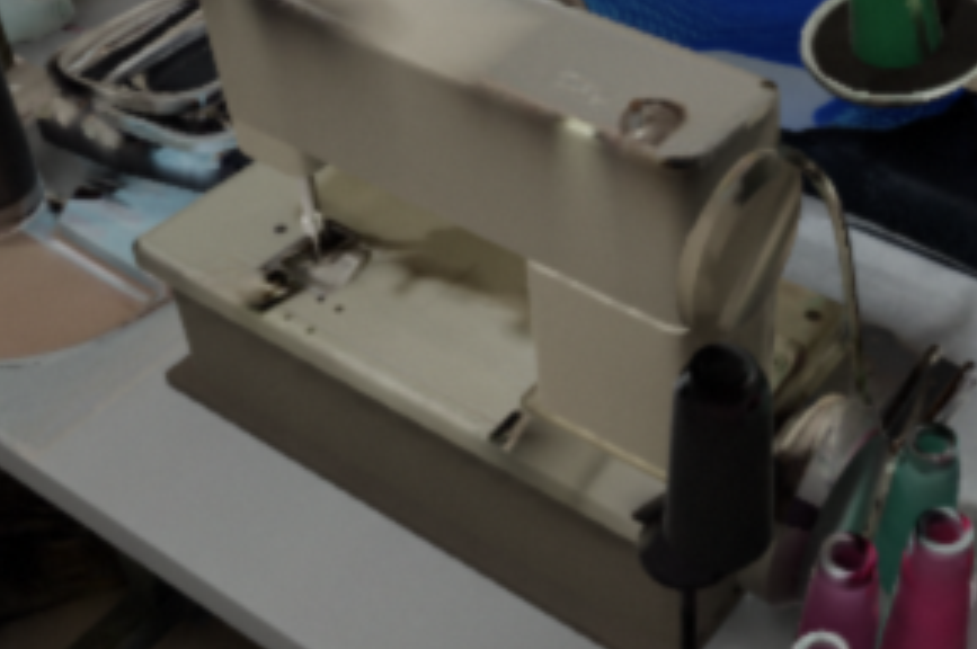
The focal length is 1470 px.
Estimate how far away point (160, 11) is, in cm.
114.6
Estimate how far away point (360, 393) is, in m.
0.811
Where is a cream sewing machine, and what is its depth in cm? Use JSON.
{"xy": [485, 201], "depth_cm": 69.1}
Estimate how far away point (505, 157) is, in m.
0.663
